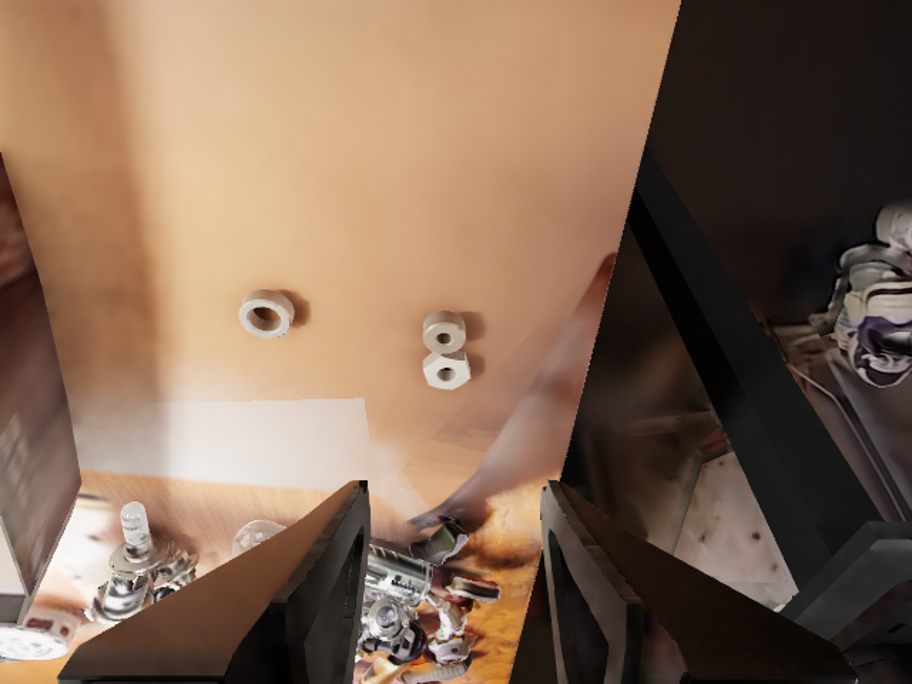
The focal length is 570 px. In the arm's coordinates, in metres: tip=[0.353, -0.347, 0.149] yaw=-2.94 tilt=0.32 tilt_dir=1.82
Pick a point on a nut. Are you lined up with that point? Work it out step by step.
Nut: pixel (432, 378)
Spot straight below the gripper: (451, 285)
Offset right in the picture: about -0.009 m
Offset up in the picture: about -0.044 m
Picture right, in the arm's axes = (cos(yaw), sin(yaw)) = (cos(-2.94), sin(-2.94)) = (-0.980, -0.200)
Picture up, in the arm's axes = (-sin(yaw), cos(yaw)) = (0.200, -0.980)
Move = offset right * picture right + offset up * picture up = -0.009 * (-0.980, -0.200) + (-0.044) * (0.200, -0.980) = (0.000, 0.045) m
Goal = tip + move = (0.353, -0.347) + (0.000, 0.045) = (0.353, -0.302) m
Length of the move = sqrt(0.000^2 + 0.045^2) = 0.045 m
Lined up (within 0.02 m)? 0.045 >= 0.02, so no
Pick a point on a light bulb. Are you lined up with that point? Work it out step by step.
Light bulb: pixel (128, 566)
Spot straight below the gripper: (451, 285)
Offset right in the picture: about -0.179 m
Offset up in the picture: about -0.172 m
Picture right, in the arm's axes = (cos(yaw), sin(yaw)) = (cos(-2.94), sin(-2.94)) = (-0.980, -0.200)
Picture up, in the arm's axes = (-sin(yaw), cos(yaw)) = (0.200, -0.980)
Move = offset right * picture right + offset up * picture up = -0.179 * (-0.980, -0.200) + (-0.172) * (0.200, -0.980) = (0.141, 0.204) m
Goal = tip + move = (0.353, -0.347) + (0.141, 0.204) = (0.494, -0.143) m
Length of the move = sqrt(0.141^2 + 0.204^2) = 0.248 m
Lined up (within 0.02 m)? 0.248 >= 0.02, so no
